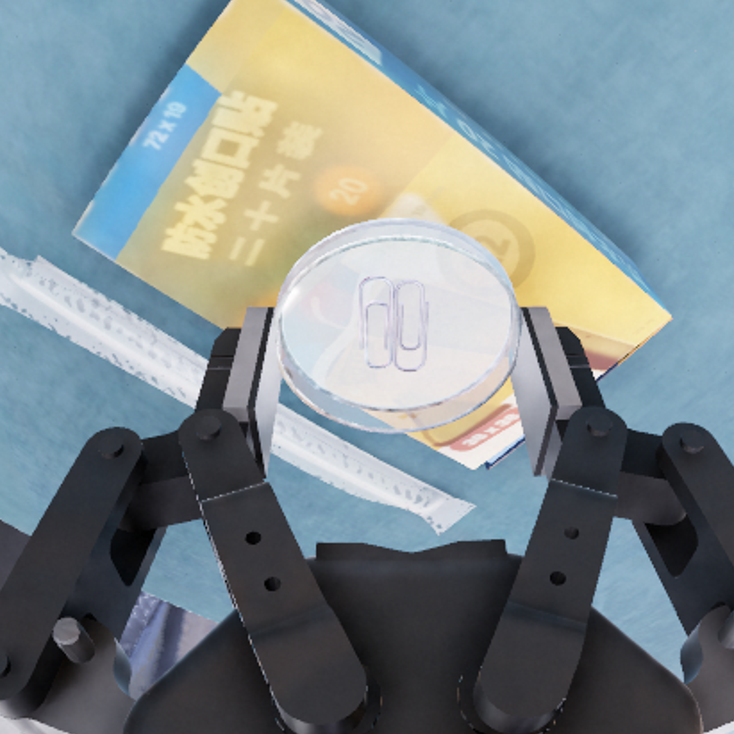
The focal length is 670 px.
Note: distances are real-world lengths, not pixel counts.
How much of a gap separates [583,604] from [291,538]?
0.044 meters

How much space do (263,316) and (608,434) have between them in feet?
0.264

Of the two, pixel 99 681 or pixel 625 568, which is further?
pixel 625 568

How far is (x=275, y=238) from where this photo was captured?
16.6 centimetres

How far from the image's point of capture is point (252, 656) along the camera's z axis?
0.299 feet

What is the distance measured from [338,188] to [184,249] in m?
0.045

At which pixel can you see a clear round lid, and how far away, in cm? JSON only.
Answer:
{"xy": [456, 275], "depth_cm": 15.5}

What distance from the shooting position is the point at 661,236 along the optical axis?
0.198m

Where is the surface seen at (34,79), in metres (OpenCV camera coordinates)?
(-0.099, -0.081, 0.166)

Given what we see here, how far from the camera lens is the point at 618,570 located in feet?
1.082

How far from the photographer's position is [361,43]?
0.146 m

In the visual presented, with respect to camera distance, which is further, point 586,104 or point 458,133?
point 586,104

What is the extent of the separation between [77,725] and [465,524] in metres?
0.229

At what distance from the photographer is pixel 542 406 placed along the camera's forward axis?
0.450 ft

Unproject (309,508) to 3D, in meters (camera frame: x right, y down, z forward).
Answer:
(-0.025, 0.063, 0.289)

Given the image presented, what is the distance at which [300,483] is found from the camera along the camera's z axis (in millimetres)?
278

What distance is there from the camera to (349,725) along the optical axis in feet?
0.261
